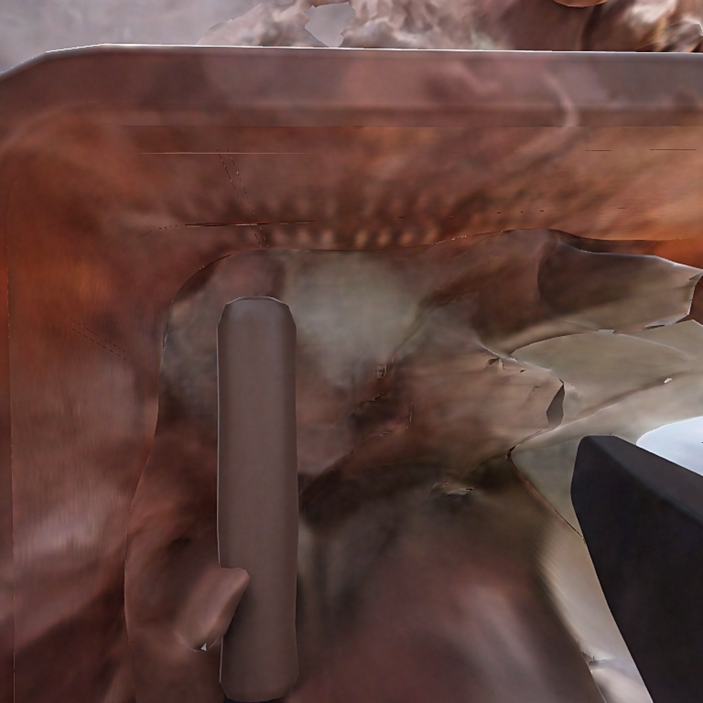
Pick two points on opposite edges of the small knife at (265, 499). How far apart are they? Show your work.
Real span ≈ 2.0 cm
Endpoints: (217, 499), (298, 499)
Span in pixels = 298 - 217 = 81 px
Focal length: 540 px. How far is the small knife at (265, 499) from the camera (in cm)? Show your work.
Distance = focal length * real span / span in pixels = 540 * 2.0 / 81 = 13.3 cm
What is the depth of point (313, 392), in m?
0.173
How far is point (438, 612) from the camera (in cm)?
12.3
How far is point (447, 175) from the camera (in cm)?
14.5
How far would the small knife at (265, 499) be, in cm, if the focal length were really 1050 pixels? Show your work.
Distance = focal length * real span / span in pixels = 1050 * 2.0 / 81 = 25.9 cm
